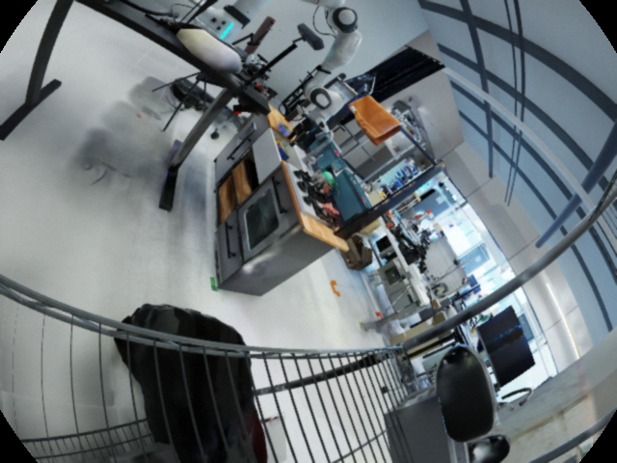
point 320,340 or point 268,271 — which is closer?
point 268,271

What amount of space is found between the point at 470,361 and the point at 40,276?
3.840 ft

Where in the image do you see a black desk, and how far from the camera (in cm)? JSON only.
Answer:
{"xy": [132, 19], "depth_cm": 41.5}

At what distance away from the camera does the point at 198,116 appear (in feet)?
6.068

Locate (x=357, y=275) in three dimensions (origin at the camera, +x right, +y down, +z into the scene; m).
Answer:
(0.513, 0.462, 2.524)

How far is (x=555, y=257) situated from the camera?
0.324 metres

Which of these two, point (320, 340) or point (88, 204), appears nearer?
point (88, 204)

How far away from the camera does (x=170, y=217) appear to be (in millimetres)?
1094

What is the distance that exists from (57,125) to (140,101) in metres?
0.750

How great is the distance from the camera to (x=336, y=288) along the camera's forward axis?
201.3 centimetres

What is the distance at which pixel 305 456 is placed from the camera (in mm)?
806

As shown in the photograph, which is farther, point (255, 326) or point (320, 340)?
point (320, 340)

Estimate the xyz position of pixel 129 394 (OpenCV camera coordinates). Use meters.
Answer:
(-0.575, 0.523, 0.516)

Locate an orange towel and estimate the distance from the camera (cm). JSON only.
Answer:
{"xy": [373, 120], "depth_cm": 107.0}

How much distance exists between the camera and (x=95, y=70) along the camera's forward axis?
1029 mm

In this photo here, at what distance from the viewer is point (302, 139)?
111.4cm

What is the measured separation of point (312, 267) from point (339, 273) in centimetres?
41.8

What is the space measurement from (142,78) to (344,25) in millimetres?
1769

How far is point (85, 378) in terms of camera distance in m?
0.427
